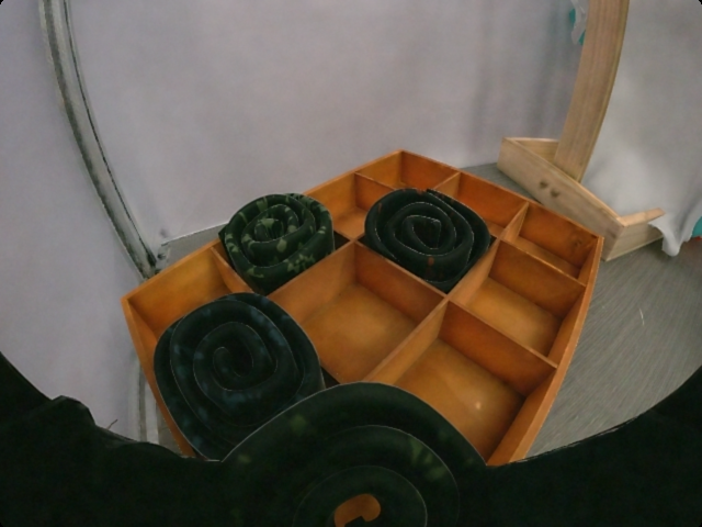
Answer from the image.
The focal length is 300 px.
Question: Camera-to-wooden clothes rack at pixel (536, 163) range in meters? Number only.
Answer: 0.341

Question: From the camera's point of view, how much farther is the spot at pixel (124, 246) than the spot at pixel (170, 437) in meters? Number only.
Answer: 0.134

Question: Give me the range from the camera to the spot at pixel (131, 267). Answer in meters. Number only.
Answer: 0.310

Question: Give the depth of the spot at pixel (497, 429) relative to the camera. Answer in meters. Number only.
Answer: 0.154

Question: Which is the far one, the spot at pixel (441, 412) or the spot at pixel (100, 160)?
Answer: spot at pixel (100, 160)

